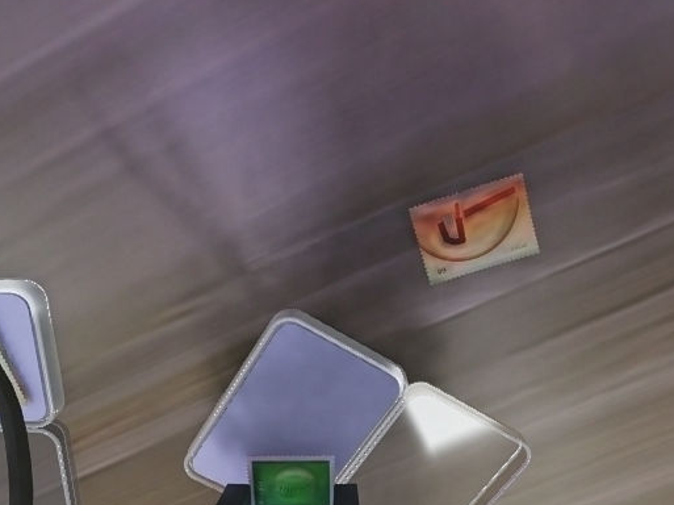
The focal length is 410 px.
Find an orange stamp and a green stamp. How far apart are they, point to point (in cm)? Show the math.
Orange stamp: pixel (447, 228), depth ≈ 14.5 cm
Green stamp: pixel (279, 491), depth ≈ 14.4 cm
Offset across the image ≈ 10.8 cm
Depth offset = 14.5 − 14.4 = 0.1 cm
Straight-line distance = √(offset across the image² + depth offset²) = √(10.8² + 0.1²) = 10.8 cm
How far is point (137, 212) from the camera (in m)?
0.143
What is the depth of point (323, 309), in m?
0.153
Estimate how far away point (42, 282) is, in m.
0.149
